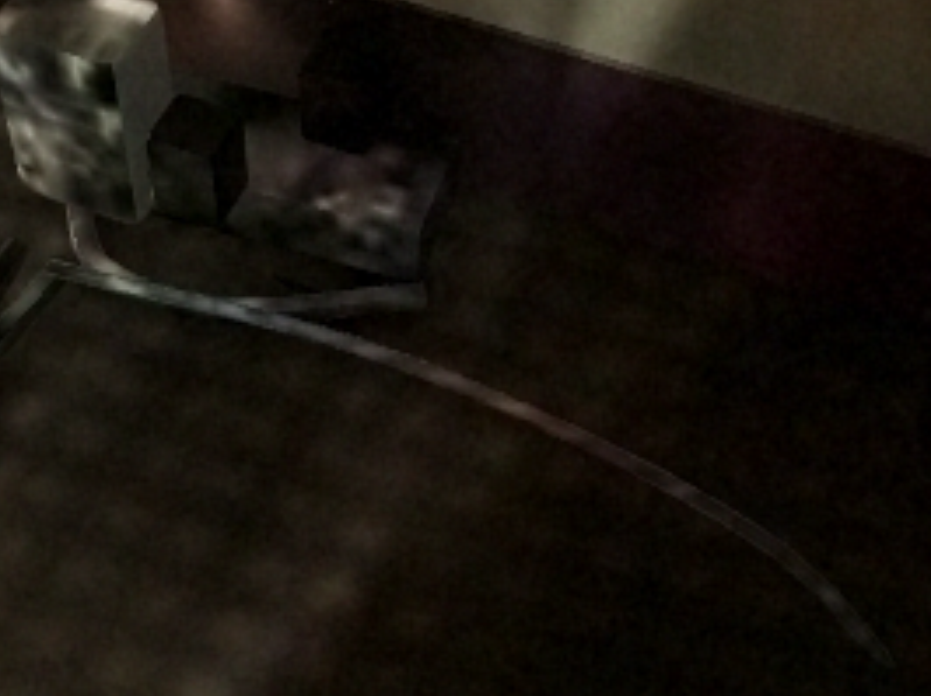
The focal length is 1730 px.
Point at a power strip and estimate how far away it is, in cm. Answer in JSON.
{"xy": [320, 187], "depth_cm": 64.6}
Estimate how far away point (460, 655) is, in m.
0.560
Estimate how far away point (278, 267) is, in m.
0.663
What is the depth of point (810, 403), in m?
0.631
